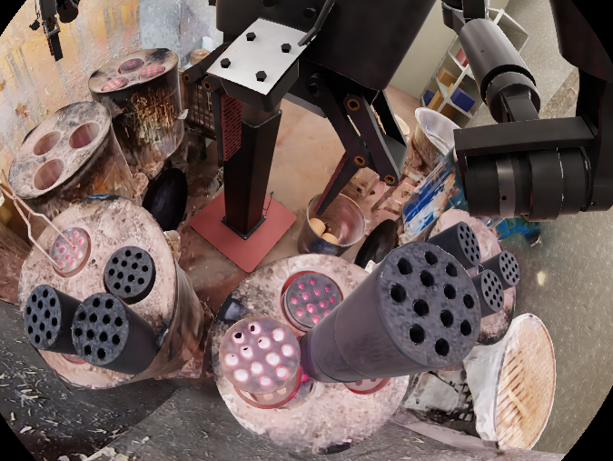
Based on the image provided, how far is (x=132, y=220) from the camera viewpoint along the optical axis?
0.380 m

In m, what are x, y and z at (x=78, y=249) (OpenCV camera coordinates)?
(-0.442, 0.041, 0.324)

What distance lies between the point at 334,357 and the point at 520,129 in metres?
0.261

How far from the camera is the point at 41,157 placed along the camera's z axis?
366 millimetres

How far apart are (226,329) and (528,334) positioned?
0.928 metres

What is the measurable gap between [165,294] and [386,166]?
0.376 m

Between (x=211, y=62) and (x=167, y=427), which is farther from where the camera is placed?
(x=167, y=427)

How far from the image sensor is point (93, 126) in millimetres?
485

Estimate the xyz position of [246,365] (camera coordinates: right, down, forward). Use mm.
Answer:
(-70, 160, 253)

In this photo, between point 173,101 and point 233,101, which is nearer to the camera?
point 233,101

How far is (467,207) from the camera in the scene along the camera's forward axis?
734mm

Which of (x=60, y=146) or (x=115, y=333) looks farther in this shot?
(x=60, y=146)

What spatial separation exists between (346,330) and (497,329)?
54.3 cm

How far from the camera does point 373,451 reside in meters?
0.451

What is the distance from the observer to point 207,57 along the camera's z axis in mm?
107

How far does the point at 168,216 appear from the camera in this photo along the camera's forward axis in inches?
45.79

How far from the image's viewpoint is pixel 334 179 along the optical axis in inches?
6.15
